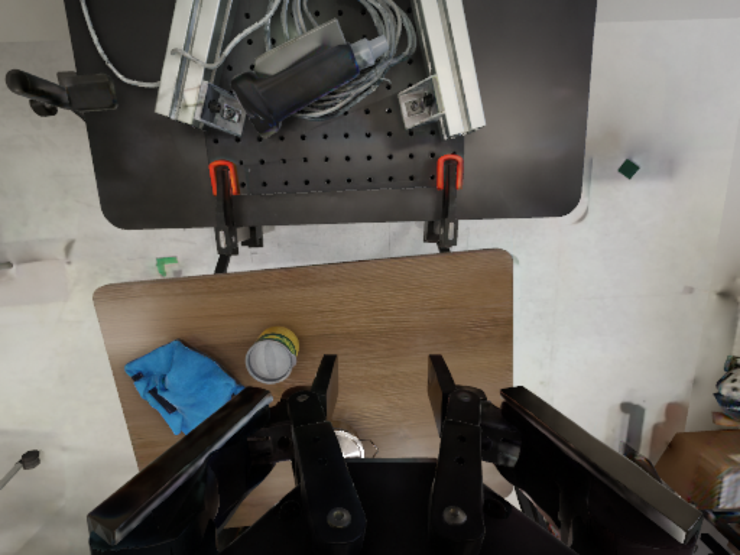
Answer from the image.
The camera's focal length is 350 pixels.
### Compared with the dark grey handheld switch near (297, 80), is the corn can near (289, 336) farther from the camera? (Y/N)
Y

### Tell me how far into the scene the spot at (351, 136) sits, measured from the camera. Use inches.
15.9

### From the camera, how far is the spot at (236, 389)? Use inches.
21.2

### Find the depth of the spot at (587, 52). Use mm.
403

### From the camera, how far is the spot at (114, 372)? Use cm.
53.9

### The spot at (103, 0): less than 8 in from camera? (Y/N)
N

